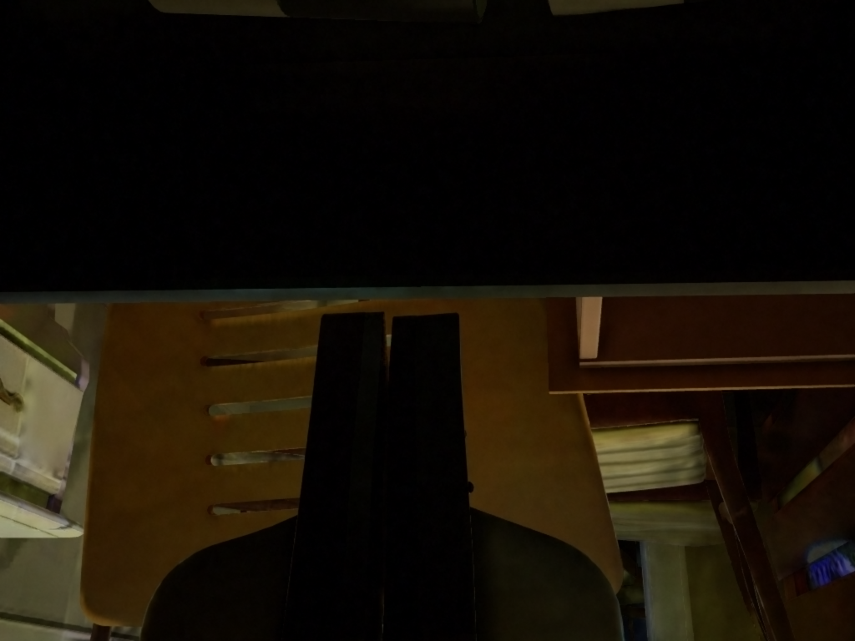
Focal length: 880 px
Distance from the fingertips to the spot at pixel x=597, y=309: 30.8 centimeters.
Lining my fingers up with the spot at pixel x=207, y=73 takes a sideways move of 3.6 centimeters to the left.
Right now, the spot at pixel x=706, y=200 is 7.1 centimeters from the gripper tips.
